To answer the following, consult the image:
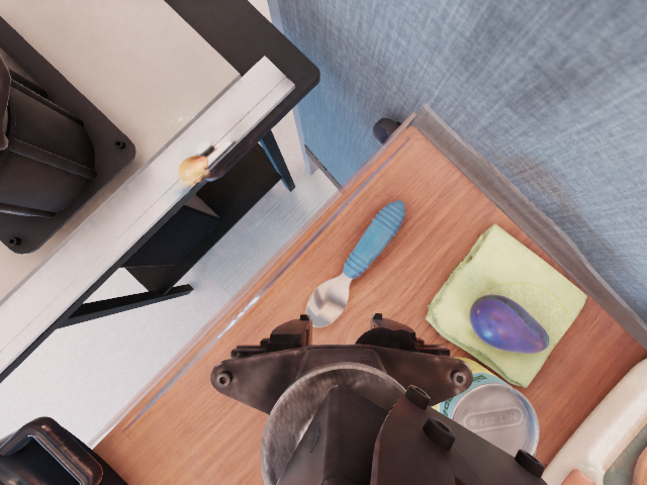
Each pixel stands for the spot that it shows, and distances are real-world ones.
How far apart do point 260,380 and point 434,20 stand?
233 mm

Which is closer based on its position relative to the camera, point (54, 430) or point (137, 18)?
point (54, 430)

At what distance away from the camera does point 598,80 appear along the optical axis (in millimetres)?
138

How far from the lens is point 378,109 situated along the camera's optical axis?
12.57 inches

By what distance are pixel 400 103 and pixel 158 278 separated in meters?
0.74

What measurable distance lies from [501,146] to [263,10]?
1.10 m

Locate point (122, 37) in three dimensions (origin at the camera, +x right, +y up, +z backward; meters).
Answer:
(-0.181, 0.186, -0.270)

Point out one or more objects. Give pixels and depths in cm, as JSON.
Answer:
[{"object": "blue-handled spoon", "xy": [383, 228], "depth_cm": 24.4}, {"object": "purple egg-shaped toy", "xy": [484, 314], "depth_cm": 21.4}]

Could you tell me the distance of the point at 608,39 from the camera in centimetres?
12.4

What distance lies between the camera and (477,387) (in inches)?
7.77

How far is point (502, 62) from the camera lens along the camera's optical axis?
169 mm

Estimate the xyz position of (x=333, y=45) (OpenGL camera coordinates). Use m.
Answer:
(0.012, 0.202, -0.293)

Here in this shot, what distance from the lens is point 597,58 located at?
0.431 ft

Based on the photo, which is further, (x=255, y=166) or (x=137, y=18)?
(x=255, y=166)

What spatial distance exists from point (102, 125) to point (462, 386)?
30.7 cm

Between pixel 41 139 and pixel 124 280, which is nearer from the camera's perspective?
pixel 41 139

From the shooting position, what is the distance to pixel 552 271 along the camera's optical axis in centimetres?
24.7

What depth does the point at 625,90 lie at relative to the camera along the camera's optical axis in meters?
0.13
